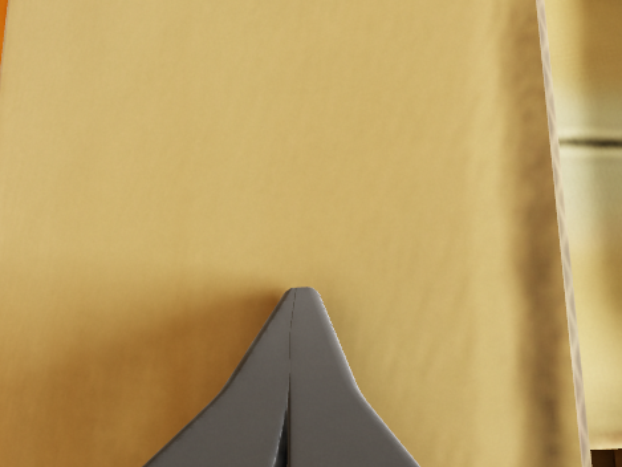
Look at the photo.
distance camera the surface at (124, 340)
Use a full sentence. -> Looking through the camera, the surface at (124, 340) is about 14.7 centimetres away.
What is the depth value of the surface at (434, 169)? Tell me briefly. -> The scene depth at the surface at (434, 169) is 11.2 centimetres.
Determine whether the surface at (174, 193) is positioned farther from the camera than the surface at (349, 374). Return a boolean. -> true
Of the surface at (57, 7) and the surface at (467, 256), which sits deeper in the scene? Use a full sentence. -> Of the surface at (57, 7) and the surface at (467, 256), the more remote from the camera is the surface at (57, 7).
